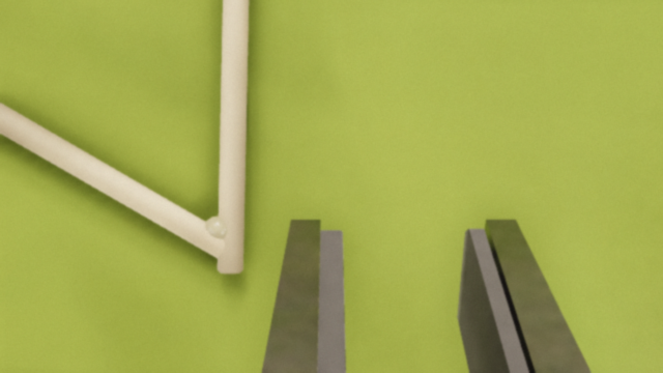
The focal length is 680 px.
Tell me how much farther the gripper must advance to line up with the point at 121,228. Measure in inches. Answer in a sentence.
=> In the gripper's forward direction, the gap from the tips to the point at 121,228 measures 1 in.
Please estimate the fingertips' distance from the point at 307,66. Measure in inches. Answer in a sentence.
=> Measured from the fingertips, the point at 307,66 is 2 in away.
If I wanted my jaws lined up with the point at 85,307, how far would I slide sideways, in inches? Answer in a sentence.
=> The left/right displacement of the point at 85,307 relative to the tool tip is 2 in left.
Align with the point at 121,228: left or right? Answer in a sentence.
=> For alignment with the point at 121,228, the direction of travel is left.
Question for the scene: gripper goes 2 in ahead in its facing direction — is the point at 85,307 still beyond it? Return a boolean.
=> false
